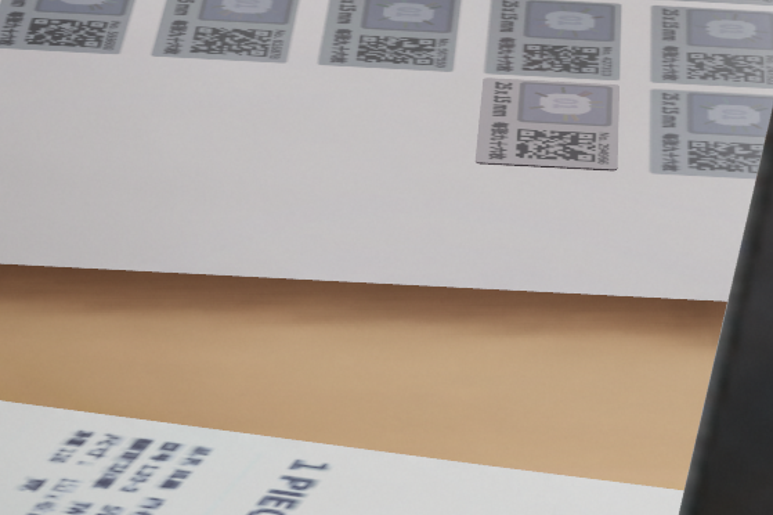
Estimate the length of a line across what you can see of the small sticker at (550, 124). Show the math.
Real span ≈ 1.5 cm
Edges: (478, 120), (618, 128)
Span in the image = √((618 − 478)² + (128 − 120)²) = 140 px
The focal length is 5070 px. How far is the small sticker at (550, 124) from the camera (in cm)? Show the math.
Depth = focal length × real span / span in the image = 5070 × 1.5 / 140 = 54.3 cm
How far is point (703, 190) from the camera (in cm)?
52.2
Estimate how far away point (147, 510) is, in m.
0.388
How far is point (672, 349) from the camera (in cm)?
49.4
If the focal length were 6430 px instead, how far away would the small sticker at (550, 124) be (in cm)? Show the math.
Depth = focal length × real span / span in the image = 6430 × 1.5 / 140 = 68.9 cm
